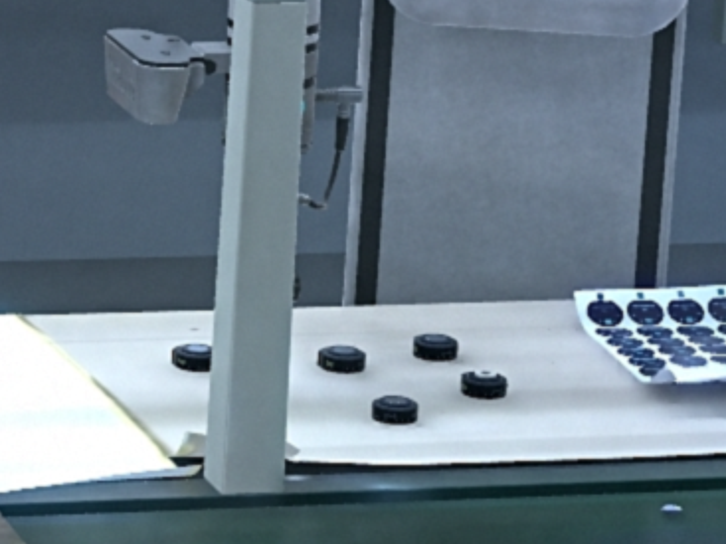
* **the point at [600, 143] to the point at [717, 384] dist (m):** 0.4
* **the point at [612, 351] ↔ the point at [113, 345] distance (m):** 0.3
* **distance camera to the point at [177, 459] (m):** 4.0
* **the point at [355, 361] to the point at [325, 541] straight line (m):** 0.3
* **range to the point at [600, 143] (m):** 4.5
